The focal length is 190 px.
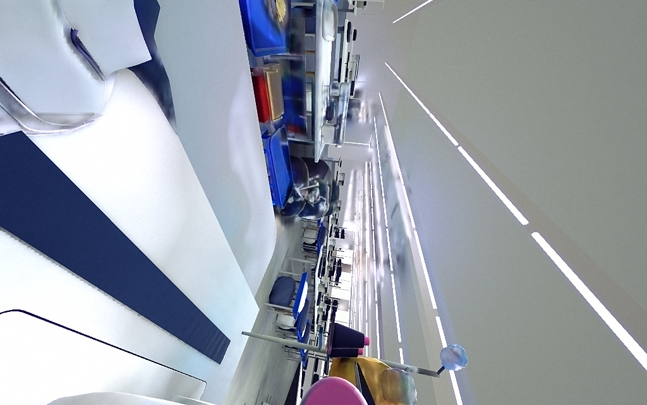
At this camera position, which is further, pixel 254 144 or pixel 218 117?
pixel 254 144

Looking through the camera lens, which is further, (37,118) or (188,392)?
(188,392)

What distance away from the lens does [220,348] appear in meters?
0.543

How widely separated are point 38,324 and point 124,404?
5.36 inches

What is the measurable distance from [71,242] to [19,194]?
0.206 ft

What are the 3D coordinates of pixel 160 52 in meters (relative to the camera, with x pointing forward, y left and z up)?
(0.303, 0.260, 0.239)

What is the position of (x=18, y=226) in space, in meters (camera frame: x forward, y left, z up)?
(0.173, 0.277, -0.022)

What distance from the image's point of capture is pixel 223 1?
419 mm

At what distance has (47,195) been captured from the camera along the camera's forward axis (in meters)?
0.188

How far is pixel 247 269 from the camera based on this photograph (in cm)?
71.2

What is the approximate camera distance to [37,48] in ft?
0.547

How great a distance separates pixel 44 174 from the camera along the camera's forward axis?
0.603 ft

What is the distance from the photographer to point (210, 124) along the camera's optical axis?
0.429 meters

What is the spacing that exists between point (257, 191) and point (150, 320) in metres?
0.460

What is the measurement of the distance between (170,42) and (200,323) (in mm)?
561

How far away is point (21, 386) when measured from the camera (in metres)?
0.190

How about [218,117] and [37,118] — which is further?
[218,117]
